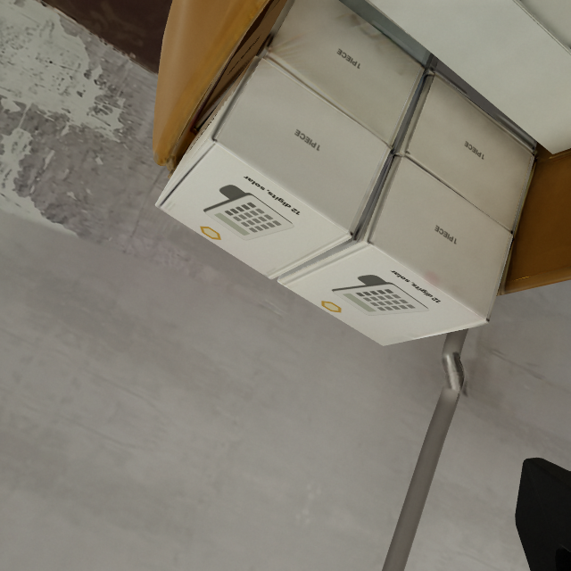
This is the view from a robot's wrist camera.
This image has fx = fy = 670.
1. I need to know which is nearer the camera, the white box at (x=285, y=166) or the spot at (x=65, y=241).
the white box at (x=285, y=166)
2. Please verify whether the lens is less than 1000 mm from the spot at (x=440, y=63). Write 1 for yes and 0 for no.
1
3. How much more distant than the spot at (x=112, y=260) is the spot at (x=556, y=408)?
around 211 mm
4. Which is more close to camera, the spot at (x=128, y=304) or the spot at (x=322, y=169)?
the spot at (x=322, y=169)
5. How far is the spot at (x=190, y=265) from me, looking through this camera?
around 851 mm
6. dist the spot at (x=322, y=169) to the white box at (x=285, y=166)?
around 30 mm
